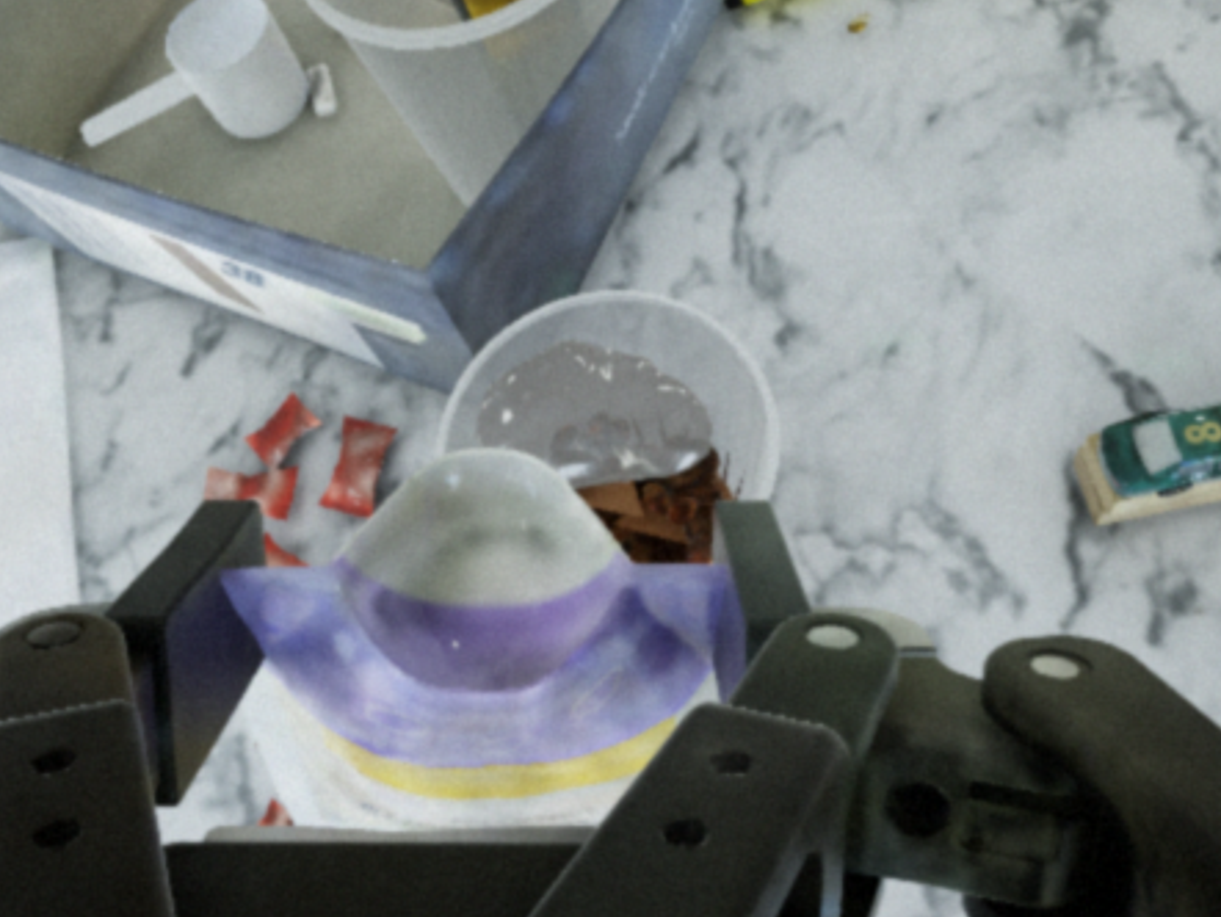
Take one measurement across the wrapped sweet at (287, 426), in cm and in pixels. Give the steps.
Physical size ≈ 2.7 cm
Edge pixels: (258, 455), (307, 408)
Apparent size = √((307 - 258)² + (455 - 408)²) = 68 px
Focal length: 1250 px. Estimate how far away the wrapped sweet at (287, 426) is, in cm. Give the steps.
Distance from the camera = focal length · physical size / apparent size = 1250 · 2.7 / 68 = 49.6 cm
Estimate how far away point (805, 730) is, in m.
0.091
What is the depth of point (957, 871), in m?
0.111
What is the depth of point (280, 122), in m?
0.567
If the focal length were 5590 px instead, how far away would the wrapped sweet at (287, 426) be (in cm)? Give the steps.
Distance from the camera = focal length · physical size / apparent size = 5590 · 2.7 / 68 = 222.0 cm
